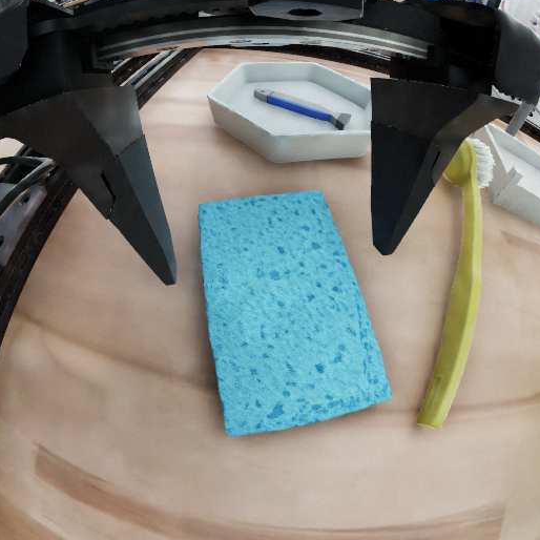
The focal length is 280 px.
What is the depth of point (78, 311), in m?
0.114
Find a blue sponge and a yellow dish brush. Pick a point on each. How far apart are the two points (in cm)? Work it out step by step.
Blue sponge: at (287, 315), depth ≈ 10.5 cm
Yellow dish brush: at (465, 160), depth ≈ 14.8 cm
Difference in the image plane ≈ 15.1 cm
Depth difference = 14.8 − 10.5 = 4.3 cm
Total distance = √(difference in the image plane² + depth difference²) = √(15.1² + 4.3²) = 15.7 cm
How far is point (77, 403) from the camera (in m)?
0.092
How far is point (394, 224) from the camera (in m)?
0.097
